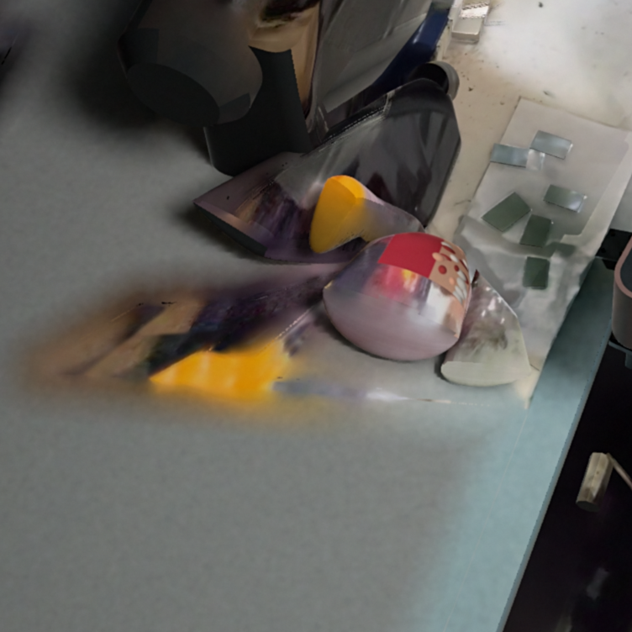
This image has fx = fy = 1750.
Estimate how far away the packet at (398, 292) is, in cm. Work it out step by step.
True size ≈ 11.0 cm
Edge pixels: (337, 274), (465, 313)
Size in pixels = √((465 - 337)² + (313 - 274)²) = 134 px
Distance = focal length · true size / size in pixels = 1750 · 11.0 / 134 = 143.7 cm
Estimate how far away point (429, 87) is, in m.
1.526
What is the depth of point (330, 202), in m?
1.417
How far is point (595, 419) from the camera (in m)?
1.964
